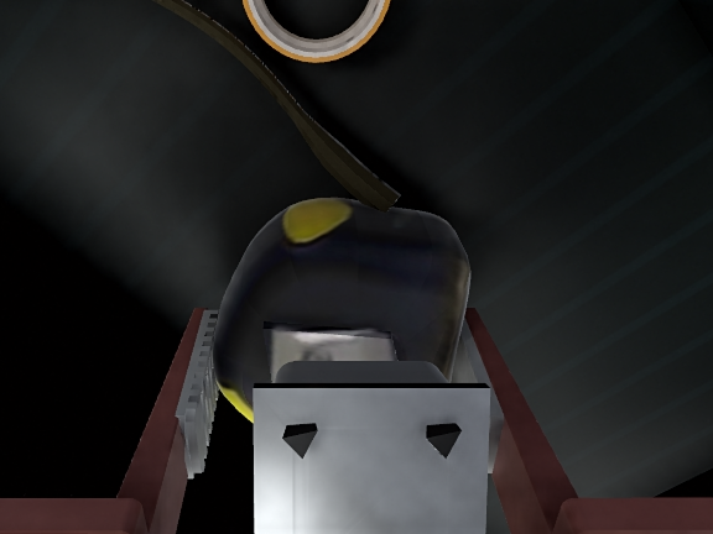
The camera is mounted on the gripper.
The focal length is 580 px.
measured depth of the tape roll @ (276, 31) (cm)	14
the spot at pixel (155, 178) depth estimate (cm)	16
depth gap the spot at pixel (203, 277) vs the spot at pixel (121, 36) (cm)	4
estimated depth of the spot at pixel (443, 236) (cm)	15
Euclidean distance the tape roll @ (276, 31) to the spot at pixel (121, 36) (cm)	4
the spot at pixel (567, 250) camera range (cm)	18
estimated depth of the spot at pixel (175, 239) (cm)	17
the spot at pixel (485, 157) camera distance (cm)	17
